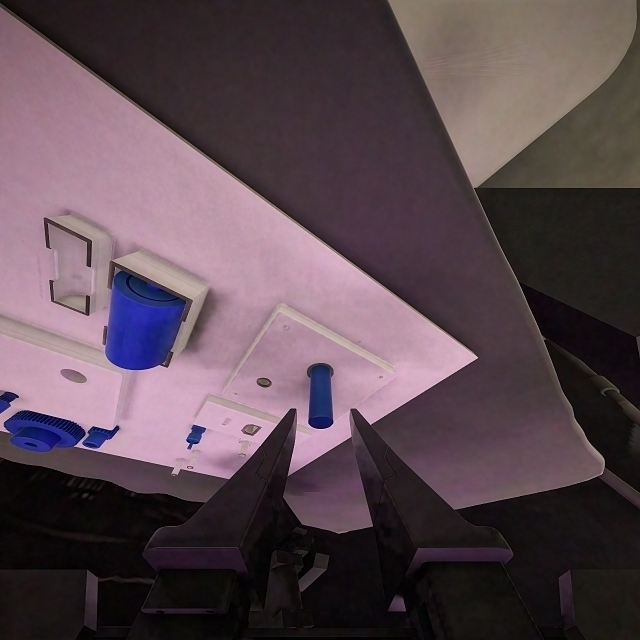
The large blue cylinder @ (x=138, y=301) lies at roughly 3.7 inches from the camera.
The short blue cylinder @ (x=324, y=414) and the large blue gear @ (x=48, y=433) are 12.1 inches apart.
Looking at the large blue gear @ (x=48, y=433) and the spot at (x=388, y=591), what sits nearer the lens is the spot at (x=388, y=591).
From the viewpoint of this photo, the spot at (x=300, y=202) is 4.1 inches away.
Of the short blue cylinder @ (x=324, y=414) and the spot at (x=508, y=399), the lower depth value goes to the short blue cylinder @ (x=324, y=414).
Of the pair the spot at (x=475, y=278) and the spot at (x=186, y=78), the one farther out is the spot at (x=475, y=278).
